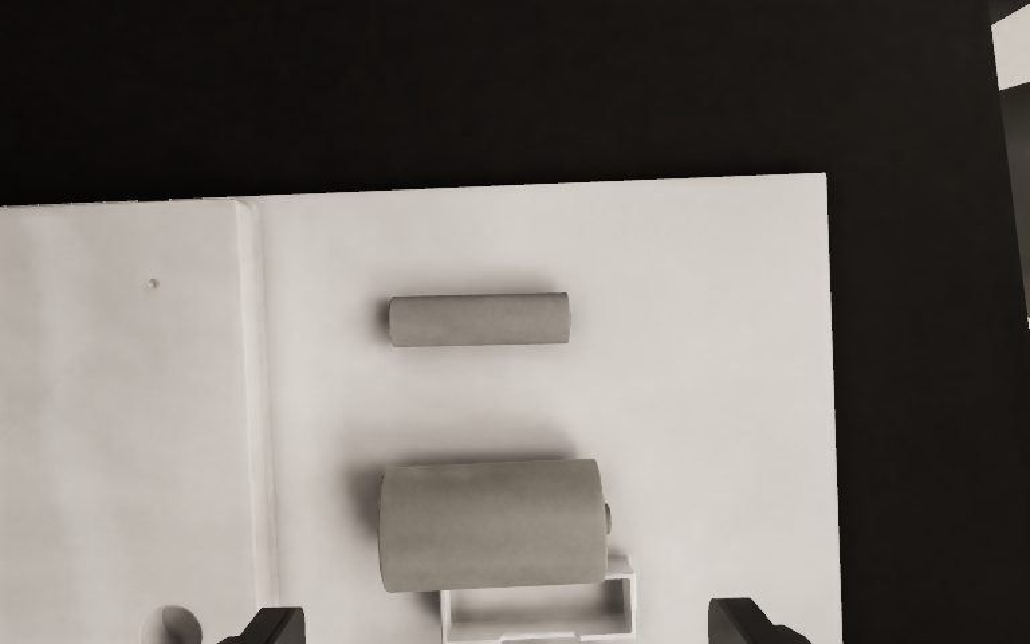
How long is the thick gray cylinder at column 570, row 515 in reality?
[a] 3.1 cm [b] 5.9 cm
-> b
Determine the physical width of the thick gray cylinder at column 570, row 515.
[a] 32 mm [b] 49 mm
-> a
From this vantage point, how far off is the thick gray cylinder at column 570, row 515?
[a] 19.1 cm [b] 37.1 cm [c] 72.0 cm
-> a
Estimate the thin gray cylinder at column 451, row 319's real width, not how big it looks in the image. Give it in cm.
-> 1.4 cm
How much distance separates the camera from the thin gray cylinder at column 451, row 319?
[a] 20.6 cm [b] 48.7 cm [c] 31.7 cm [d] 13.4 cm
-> a
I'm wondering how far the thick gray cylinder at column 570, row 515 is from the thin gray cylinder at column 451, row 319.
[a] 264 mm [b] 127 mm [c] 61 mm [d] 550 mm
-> c
